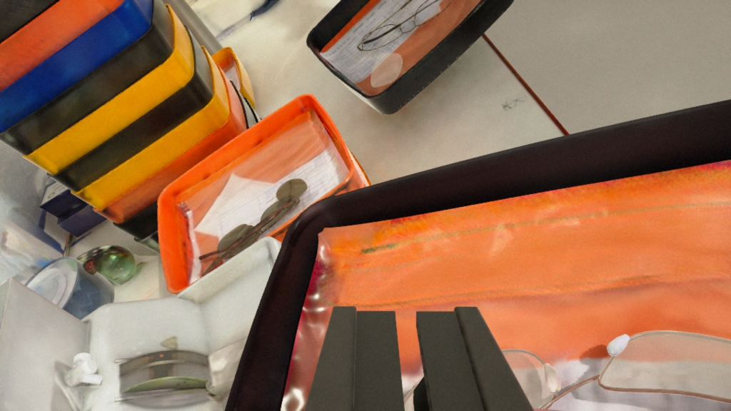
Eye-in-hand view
What's the approach distance from the fingertips to the surface at (564, 314)? 0.083 metres
Side offset from my fingertips to the surface at (564, 314)? 0.064 metres to the right
What depth does the camera see the surface at (494, 315) at? 0.215 metres
